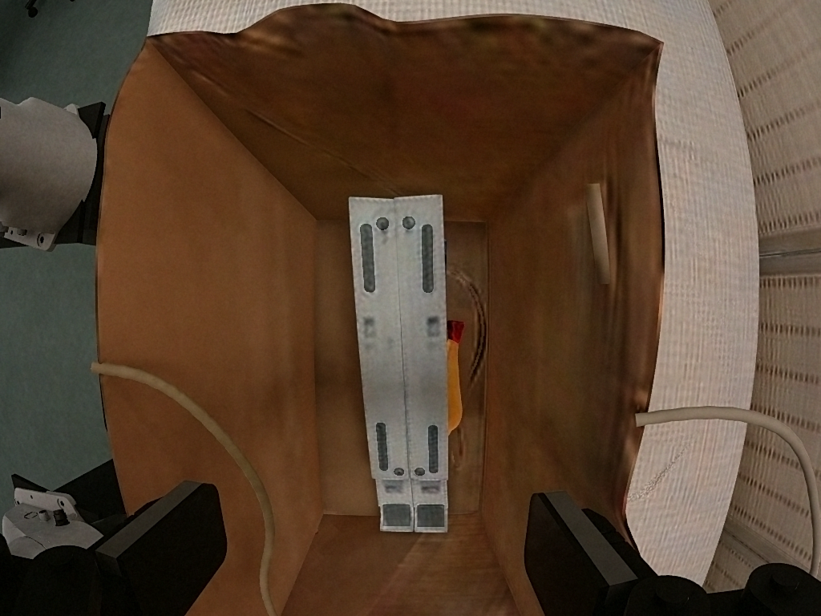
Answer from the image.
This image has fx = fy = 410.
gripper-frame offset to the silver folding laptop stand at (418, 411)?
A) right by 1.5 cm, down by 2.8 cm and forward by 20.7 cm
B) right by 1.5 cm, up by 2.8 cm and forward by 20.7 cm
A) right by 1.5 cm, down by 2.8 cm and forward by 20.7 cm
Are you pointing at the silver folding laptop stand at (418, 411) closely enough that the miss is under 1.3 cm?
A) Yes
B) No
B) No
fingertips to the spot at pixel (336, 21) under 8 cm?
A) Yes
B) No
B) No
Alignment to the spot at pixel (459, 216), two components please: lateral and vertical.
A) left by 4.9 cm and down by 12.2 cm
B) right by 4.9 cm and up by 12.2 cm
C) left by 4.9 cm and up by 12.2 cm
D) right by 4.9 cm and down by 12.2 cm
B) right by 4.9 cm and up by 12.2 cm
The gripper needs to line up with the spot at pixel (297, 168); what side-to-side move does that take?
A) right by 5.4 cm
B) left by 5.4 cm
B) left by 5.4 cm
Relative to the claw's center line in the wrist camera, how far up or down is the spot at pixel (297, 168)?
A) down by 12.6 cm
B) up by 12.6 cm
B) up by 12.6 cm
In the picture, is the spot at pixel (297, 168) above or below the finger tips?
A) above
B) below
A) above
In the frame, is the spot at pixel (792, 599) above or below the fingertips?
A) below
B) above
A) below
